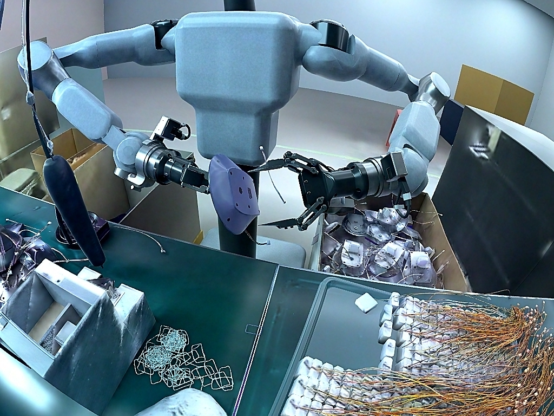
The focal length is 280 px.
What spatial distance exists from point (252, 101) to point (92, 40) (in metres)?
0.42

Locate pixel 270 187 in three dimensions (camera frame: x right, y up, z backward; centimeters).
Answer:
(-4.7, 15.3, -214.9)

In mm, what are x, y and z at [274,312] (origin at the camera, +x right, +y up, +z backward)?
(-4, -171, -443)

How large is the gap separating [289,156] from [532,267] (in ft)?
4.34

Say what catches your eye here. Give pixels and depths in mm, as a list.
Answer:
- grey open-top box (38, 325): 271 mm
- purple housing (236, 188): 376 mm

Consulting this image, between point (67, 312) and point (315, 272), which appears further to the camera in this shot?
point (315, 272)

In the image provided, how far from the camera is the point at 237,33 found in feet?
1.67

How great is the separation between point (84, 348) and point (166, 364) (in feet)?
0.45

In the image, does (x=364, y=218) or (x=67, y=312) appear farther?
(x=364, y=218)

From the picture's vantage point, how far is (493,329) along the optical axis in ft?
1.24

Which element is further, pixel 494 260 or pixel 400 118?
pixel 494 260

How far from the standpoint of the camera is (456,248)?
1.66 metres

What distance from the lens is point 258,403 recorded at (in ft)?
1.04

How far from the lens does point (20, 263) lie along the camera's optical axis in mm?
380

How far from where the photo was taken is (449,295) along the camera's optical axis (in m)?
0.48

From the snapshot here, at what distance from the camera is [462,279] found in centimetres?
66.7

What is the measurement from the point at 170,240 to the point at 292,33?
497mm

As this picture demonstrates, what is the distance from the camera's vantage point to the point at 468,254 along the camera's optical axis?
1.50 metres
